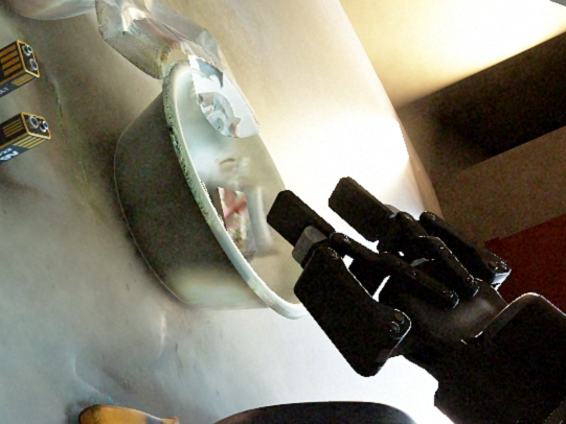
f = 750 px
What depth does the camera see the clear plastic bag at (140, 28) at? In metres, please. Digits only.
0.660
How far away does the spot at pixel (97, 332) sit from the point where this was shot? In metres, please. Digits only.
0.553
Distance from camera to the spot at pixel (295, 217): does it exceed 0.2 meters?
Yes.
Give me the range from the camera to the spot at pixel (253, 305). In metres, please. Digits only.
0.678
